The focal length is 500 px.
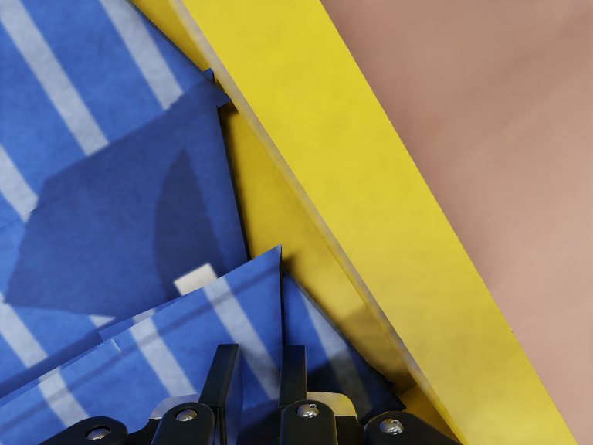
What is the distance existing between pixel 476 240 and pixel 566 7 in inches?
3.35

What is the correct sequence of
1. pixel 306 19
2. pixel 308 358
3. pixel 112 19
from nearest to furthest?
pixel 306 19 < pixel 112 19 < pixel 308 358

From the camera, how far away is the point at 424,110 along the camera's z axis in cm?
16.9

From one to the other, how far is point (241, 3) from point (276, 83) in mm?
16

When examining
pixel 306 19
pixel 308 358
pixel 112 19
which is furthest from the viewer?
pixel 308 358

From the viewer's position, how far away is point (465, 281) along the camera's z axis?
0.108 m

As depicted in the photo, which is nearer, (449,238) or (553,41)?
(449,238)

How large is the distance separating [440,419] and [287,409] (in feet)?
0.230

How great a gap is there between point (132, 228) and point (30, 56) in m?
0.055

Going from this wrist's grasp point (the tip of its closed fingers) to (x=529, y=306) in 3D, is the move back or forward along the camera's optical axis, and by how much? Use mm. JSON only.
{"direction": "forward", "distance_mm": 29}

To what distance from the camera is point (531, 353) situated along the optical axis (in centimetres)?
19.1

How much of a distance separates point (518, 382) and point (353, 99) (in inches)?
2.93

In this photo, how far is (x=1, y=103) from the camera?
0.457ft

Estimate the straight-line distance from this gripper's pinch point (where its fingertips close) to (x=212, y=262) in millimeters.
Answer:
39

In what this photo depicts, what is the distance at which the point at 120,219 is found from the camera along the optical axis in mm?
152

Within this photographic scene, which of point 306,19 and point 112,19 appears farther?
point 112,19

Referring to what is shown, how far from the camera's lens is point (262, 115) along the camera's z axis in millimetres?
96

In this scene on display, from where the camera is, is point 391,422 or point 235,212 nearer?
point 391,422

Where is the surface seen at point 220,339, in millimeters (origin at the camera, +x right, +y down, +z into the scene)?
(-24, 37, 156)

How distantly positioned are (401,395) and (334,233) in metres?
0.104

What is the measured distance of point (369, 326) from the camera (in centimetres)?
17.5

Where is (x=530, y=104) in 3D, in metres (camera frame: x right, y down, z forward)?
(0.082, -0.041, 0.173)

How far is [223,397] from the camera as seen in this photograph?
124 millimetres

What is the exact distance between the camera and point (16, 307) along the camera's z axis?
153 millimetres

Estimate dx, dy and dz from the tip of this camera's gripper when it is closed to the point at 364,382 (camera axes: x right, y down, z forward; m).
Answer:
(0.034, 0.007, 0.010)

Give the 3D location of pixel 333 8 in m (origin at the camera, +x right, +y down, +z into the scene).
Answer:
(0.012, -0.069, 0.159)

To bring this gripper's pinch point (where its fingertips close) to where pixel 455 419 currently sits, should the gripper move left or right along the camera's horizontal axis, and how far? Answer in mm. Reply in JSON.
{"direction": "right", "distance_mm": 48}
